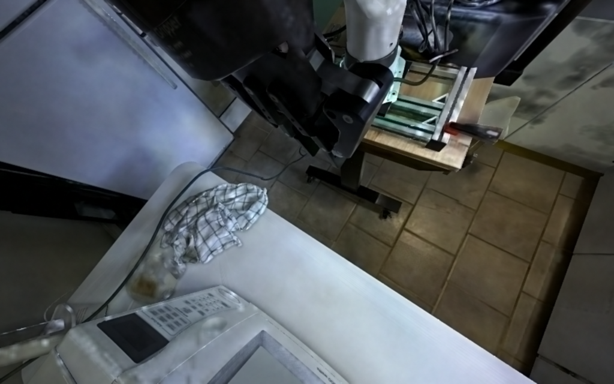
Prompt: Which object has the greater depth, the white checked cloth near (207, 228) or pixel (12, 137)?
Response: Pixel (12, 137) is the more distant one.

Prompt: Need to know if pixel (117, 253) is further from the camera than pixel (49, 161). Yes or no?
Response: No.

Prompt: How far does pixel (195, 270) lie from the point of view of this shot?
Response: It's about 52.6 cm away.

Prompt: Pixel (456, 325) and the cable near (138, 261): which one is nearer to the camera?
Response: the cable near (138, 261)

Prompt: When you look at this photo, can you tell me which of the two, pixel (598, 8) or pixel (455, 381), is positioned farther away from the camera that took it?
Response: Pixel (598, 8).

